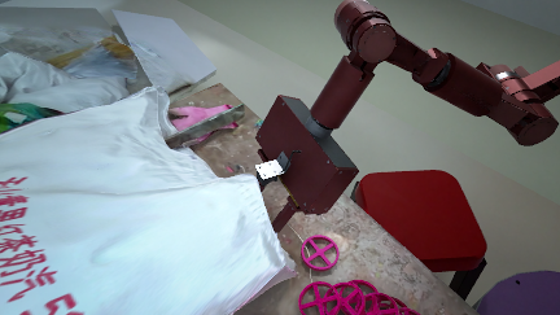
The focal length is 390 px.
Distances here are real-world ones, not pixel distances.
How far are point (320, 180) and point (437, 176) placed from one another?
71.7 cm

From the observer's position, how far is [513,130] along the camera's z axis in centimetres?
61.9

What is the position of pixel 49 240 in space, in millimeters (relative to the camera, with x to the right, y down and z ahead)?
(-280, 101, 478)

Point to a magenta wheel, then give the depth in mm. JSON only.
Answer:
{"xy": [316, 284], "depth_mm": 607}

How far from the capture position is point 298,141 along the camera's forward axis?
0.528m

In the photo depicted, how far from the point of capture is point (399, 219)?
39.16 inches

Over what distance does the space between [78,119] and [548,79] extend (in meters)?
0.820

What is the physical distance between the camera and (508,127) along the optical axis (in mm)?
612

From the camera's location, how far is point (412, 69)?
52.4 cm

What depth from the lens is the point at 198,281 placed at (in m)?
0.487

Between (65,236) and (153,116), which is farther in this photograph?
(153,116)

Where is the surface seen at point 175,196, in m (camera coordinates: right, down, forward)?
(-0.141, 0.053, 0.526)

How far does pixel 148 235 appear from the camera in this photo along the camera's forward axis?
0.490 m

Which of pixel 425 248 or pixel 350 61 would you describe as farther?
pixel 425 248

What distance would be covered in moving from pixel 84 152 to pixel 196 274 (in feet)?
1.021

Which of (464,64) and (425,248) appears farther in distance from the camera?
(425,248)

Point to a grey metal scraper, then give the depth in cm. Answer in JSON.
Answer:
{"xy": [192, 135], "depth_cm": 80.4}

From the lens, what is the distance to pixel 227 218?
50.9 centimetres

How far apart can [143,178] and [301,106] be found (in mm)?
265
